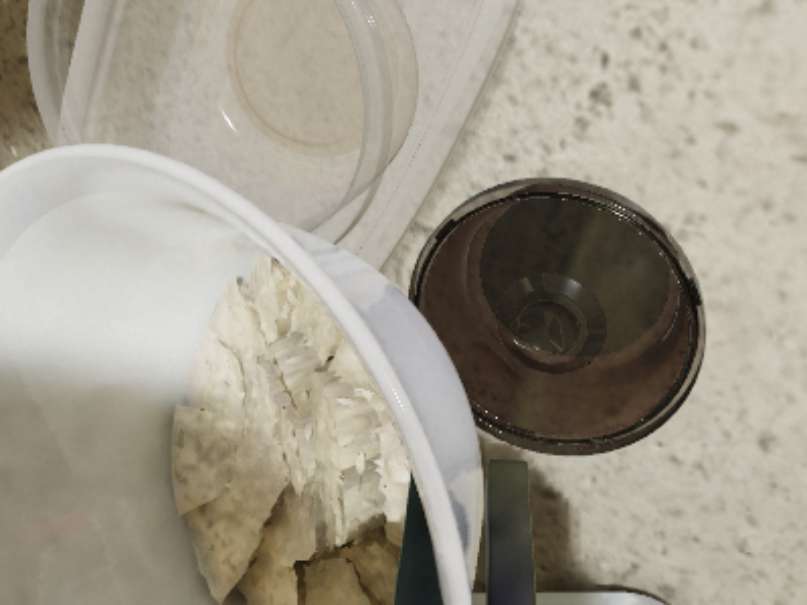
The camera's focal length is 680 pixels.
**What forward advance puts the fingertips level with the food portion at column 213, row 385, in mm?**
about 55 mm

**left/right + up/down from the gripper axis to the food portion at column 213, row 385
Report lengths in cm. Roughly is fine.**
left 7 cm, then down 3 cm

